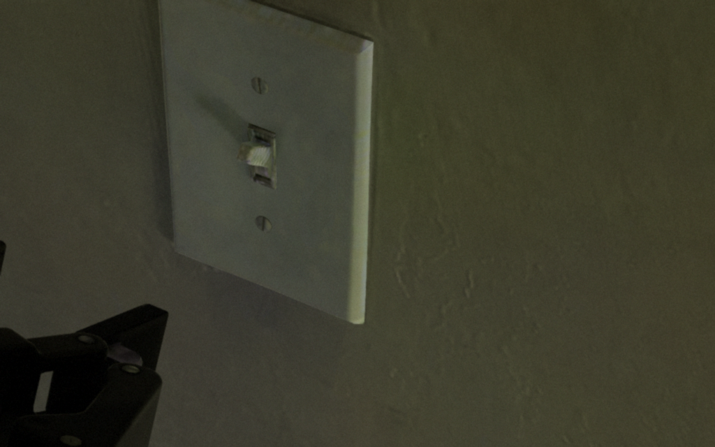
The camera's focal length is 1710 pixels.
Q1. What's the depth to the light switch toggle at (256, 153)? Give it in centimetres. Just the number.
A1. 57.2

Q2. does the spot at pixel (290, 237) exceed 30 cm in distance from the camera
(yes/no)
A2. yes

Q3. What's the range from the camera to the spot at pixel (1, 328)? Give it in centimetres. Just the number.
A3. 42.0

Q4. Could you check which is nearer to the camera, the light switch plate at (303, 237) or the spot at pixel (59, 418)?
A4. spot at pixel (59, 418)

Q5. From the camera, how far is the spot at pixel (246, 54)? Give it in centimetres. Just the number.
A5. 56.0

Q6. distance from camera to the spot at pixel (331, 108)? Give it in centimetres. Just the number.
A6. 55.4

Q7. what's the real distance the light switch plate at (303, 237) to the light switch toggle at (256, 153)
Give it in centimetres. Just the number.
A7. 4.3

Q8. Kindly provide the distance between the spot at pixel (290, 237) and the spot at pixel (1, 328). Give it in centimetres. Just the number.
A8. 19.6

